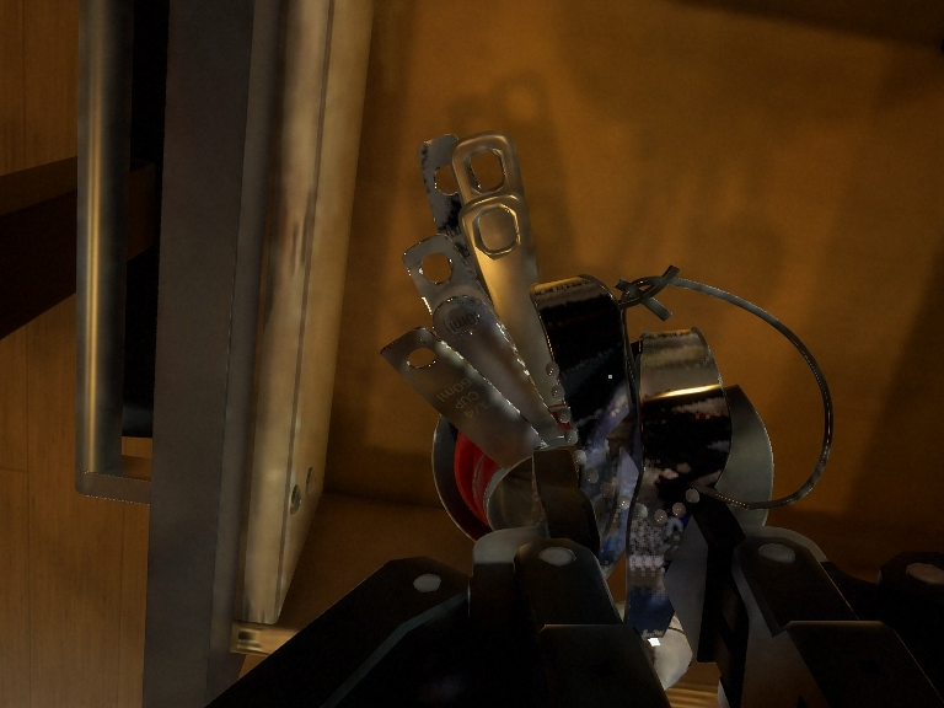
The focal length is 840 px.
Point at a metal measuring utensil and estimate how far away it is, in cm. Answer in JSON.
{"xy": [497, 141], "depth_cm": 25.3}
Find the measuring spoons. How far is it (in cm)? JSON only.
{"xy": [643, 393], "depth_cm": 12.2}
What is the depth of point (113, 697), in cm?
133.0
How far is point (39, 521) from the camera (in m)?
1.223
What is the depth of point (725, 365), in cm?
33.1
